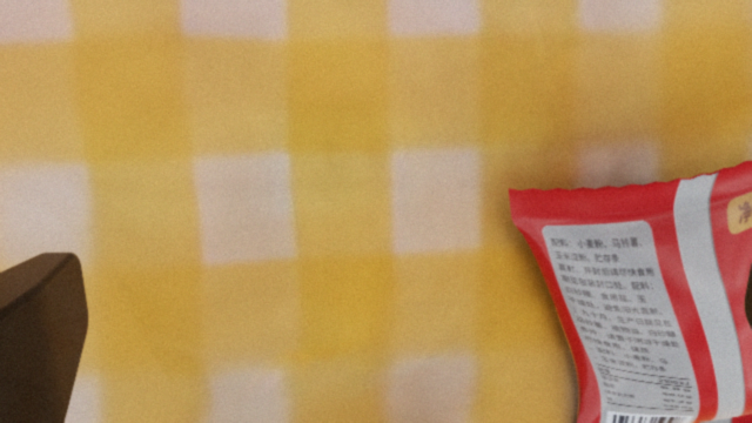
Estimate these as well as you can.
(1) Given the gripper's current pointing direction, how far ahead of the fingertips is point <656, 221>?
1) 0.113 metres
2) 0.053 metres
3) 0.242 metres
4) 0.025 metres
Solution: 1) 0.113 metres
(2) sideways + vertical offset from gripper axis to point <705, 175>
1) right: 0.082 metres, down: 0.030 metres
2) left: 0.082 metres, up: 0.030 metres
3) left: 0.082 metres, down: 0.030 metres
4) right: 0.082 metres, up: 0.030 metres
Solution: 1) right: 0.082 metres, down: 0.030 metres
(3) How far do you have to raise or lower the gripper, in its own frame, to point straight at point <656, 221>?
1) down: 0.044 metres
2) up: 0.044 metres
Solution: 1) down: 0.044 metres
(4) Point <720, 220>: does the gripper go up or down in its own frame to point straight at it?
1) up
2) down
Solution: 2) down
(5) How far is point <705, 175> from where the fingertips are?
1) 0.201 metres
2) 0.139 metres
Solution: 2) 0.139 metres
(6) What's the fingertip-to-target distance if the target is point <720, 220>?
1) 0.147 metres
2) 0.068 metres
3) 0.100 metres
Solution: 1) 0.147 metres
